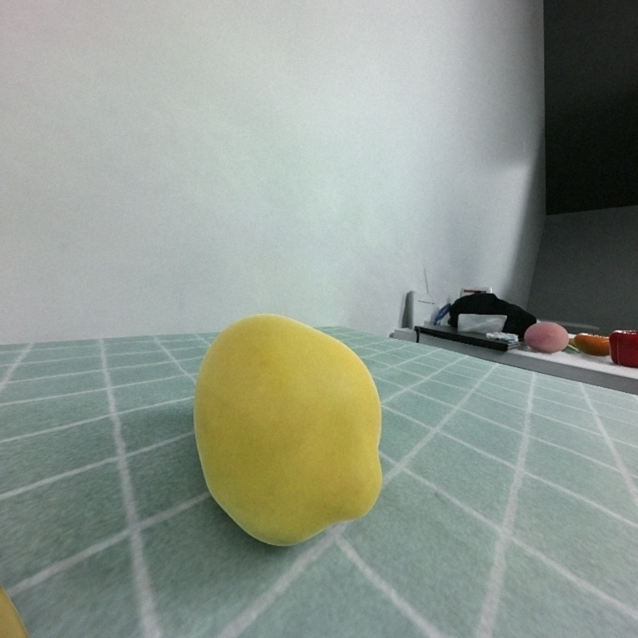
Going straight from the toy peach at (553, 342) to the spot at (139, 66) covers 34.2 in.
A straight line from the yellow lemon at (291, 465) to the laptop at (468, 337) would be 26.1 in long.
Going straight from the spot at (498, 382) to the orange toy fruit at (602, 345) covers 24.9 in.
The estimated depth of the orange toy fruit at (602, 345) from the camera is 23.0 in.
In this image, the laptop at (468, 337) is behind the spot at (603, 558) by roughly 20.2 in.
